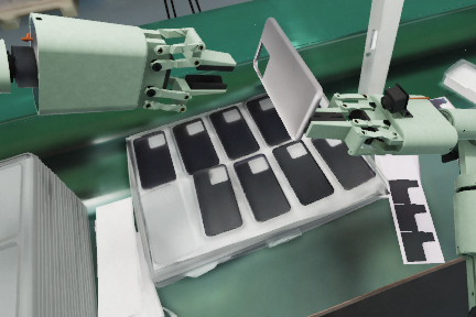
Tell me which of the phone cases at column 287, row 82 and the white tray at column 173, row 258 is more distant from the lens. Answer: The white tray.
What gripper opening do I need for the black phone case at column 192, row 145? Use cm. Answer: 8.1 cm.
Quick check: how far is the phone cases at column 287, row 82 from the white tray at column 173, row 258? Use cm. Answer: 45.4 cm.
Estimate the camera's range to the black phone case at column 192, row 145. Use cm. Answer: 88.6 cm.
